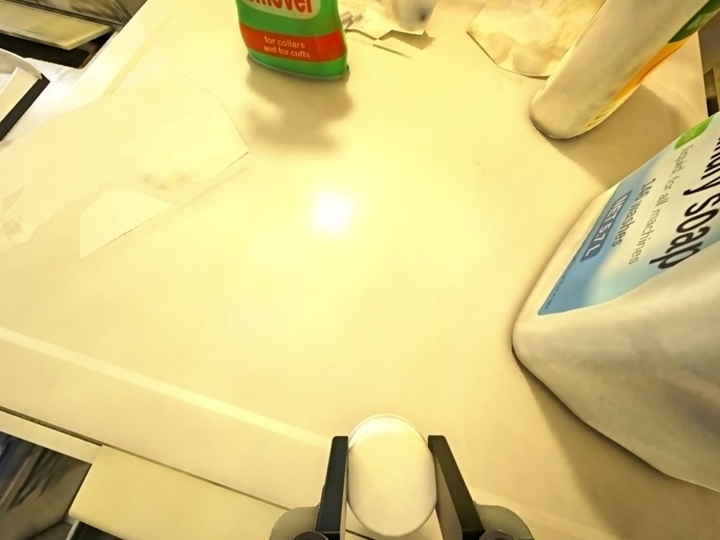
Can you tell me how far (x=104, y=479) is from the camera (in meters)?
0.191

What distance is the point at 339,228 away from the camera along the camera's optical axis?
25.4 cm

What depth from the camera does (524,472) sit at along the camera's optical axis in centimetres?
19.9

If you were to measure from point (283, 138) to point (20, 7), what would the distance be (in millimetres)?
571

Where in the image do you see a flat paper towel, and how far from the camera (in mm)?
(126, 125), 280 mm

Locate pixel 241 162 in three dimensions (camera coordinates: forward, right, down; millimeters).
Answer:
(272, -117, -107)

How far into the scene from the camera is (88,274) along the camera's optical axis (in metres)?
0.235

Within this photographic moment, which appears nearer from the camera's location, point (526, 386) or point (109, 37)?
point (526, 386)

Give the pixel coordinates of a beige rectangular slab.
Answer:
(8,12)

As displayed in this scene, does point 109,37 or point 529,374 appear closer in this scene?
point 529,374

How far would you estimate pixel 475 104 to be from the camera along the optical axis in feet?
0.994

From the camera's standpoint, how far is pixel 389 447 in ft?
0.332

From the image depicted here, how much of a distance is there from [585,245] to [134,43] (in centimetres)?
50.7

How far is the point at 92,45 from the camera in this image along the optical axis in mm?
439

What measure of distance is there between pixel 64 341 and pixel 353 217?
252 millimetres

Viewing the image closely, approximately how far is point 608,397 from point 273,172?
1.024ft

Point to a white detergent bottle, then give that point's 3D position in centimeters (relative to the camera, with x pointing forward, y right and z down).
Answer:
(618,31), at (20.7, 20.2, -18.6)

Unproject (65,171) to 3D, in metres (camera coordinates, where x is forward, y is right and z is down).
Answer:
(0.262, -0.277, -0.093)

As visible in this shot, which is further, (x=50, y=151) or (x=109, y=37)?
(x=109, y=37)

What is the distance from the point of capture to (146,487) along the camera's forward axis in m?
0.190
